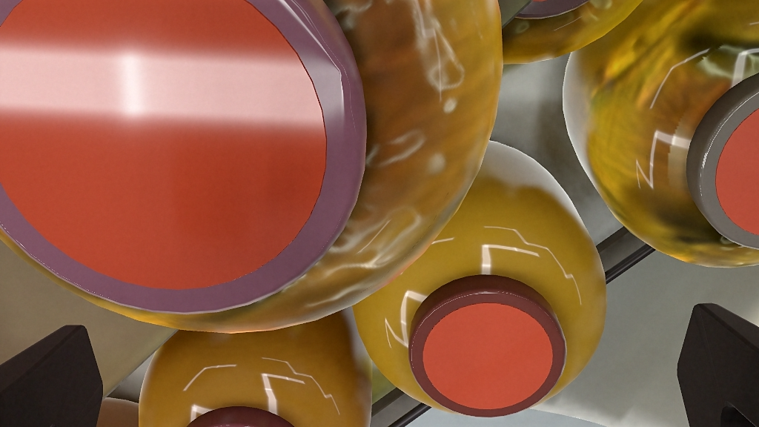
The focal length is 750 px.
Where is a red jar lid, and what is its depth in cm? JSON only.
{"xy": [452, 353], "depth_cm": 33.3}
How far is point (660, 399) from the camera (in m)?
0.37
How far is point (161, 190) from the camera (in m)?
0.13
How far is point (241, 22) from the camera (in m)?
0.12
